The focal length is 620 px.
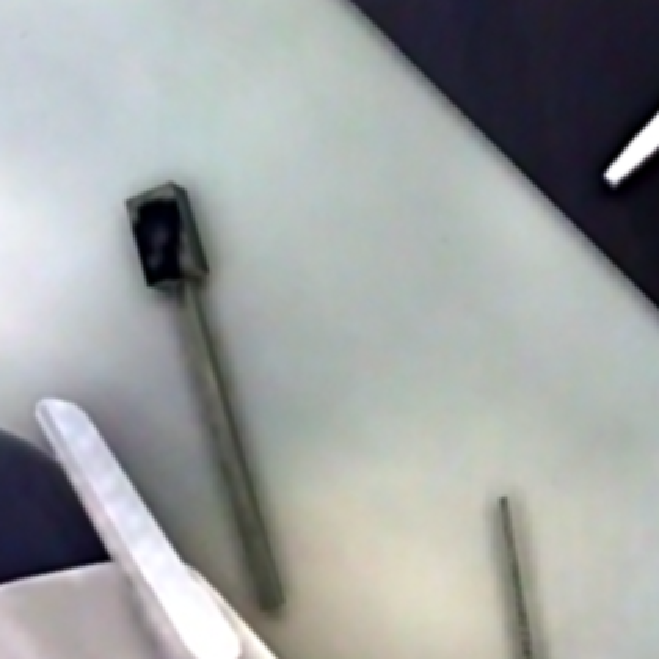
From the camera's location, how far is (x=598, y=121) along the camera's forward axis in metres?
0.21

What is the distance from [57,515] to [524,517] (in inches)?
5.70

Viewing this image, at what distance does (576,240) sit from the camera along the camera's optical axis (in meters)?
0.21

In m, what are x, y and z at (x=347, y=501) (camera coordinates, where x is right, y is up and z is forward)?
(0.011, -0.064, 0.231)

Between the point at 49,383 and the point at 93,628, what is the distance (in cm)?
14.3

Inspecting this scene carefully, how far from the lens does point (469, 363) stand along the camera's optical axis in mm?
220

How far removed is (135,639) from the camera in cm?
17.0

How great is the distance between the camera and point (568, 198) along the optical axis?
8.29 inches

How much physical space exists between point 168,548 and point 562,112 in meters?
0.20

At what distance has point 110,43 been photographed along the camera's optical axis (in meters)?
0.31

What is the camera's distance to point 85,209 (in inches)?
11.73

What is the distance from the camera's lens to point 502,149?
0.734 feet

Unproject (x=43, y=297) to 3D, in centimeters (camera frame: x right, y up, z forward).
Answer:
(-10.6, 1.1, 29.9)

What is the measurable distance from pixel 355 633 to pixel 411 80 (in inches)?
8.23
